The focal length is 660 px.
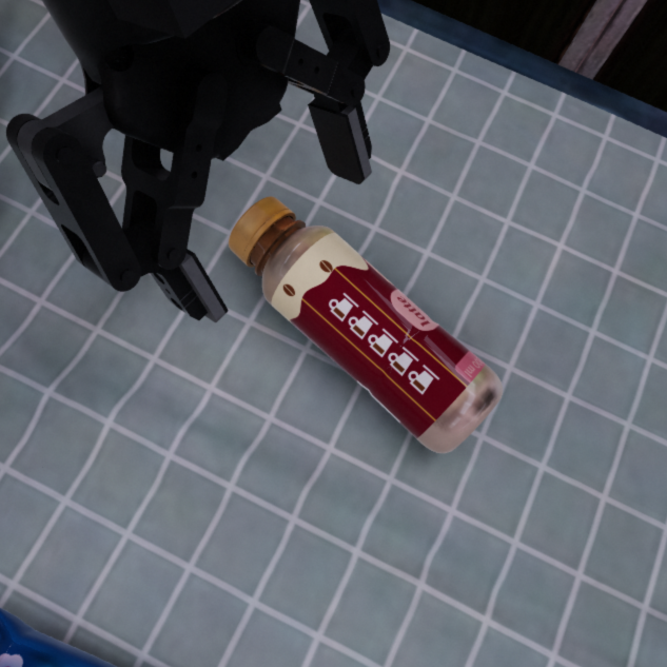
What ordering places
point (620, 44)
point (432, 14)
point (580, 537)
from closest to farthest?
point (580, 537), point (432, 14), point (620, 44)

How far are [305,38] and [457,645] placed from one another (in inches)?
15.78

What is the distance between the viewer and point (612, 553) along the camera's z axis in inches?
14.71

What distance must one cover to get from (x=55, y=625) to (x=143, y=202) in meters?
0.229

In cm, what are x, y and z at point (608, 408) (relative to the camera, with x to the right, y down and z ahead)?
(16.5, 4.5, 40.2)

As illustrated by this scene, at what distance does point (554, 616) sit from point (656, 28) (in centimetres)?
71.2

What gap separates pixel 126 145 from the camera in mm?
232

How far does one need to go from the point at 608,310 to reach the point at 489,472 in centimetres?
13.3

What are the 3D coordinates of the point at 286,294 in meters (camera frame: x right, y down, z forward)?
(-0.026, -0.021, 0.359)

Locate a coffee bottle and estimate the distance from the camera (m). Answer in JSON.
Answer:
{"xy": [311, 293], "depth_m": 0.353}

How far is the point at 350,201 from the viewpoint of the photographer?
431mm

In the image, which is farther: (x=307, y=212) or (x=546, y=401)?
(x=307, y=212)

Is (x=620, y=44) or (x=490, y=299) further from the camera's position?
(x=620, y=44)

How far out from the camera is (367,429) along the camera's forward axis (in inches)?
15.05

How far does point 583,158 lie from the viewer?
1.504ft

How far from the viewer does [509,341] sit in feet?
1.343

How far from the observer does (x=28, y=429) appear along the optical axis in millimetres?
361

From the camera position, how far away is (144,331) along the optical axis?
0.388 metres
